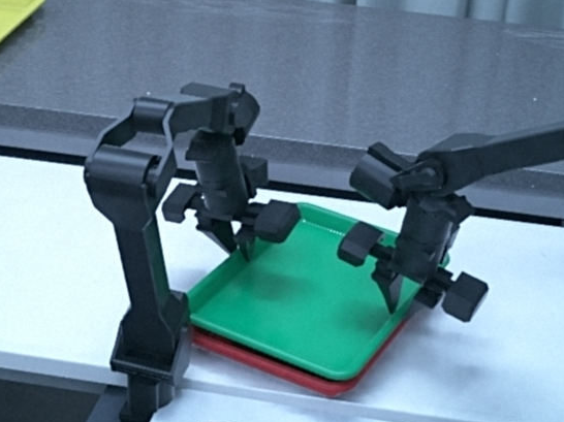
(1) Identify whichever of pixel (121, 130) and pixel (280, 382) lies farther from the camera.
Solution: Pixel (280, 382)
(2) In this picture, how far from the camera is pixel (463, 62), in m? No need to be exact.
Solution: 2.1 meters
(3) Answer this for the image: pixel (122, 71) closer to the camera than pixel (338, 1)? Write 1 for yes and 0 for no.
Solution: 1
(4) For my depth test, please say which of pixel (492, 330) and pixel (132, 47) is the farther object.
Solution: Pixel (132, 47)
